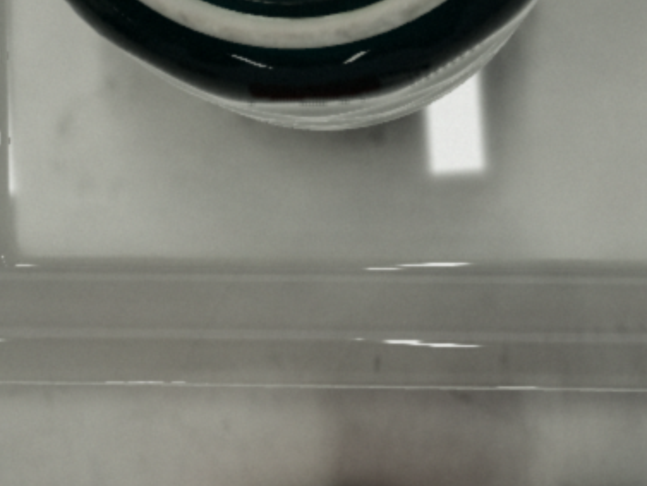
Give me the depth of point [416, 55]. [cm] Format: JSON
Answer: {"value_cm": 15.3}
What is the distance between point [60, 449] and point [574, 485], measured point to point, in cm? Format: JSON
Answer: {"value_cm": 10.7}
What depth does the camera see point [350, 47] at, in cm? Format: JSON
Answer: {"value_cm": 15.2}
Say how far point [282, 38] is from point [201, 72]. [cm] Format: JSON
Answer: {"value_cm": 1.2}
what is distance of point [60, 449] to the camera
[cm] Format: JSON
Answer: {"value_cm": 25.0}
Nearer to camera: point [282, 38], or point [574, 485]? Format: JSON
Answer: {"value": "point [282, 38]"}
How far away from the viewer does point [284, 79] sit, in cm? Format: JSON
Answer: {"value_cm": 15.4}
